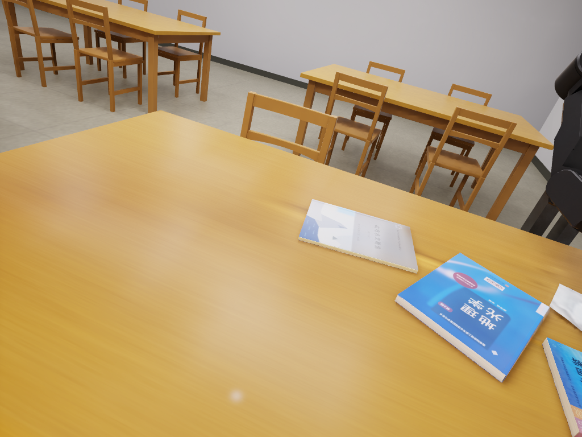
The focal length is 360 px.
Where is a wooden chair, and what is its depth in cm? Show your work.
Pixel: (321, 119)
Edge pixels: (243, 114), (331, 140)
Apparent size = sqrt((331 - 243)^2 + (140 - 114)^2) = 92 px
True size ≈ 37.3 cm
Distance = focal length * true size / apparent size = 360 * 37.3 / 92 = 146.0 cm
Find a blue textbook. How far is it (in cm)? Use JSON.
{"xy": [450, 307], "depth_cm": 66.9}
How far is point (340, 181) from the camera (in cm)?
110.7
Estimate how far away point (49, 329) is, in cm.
47.7
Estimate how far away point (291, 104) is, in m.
1.409
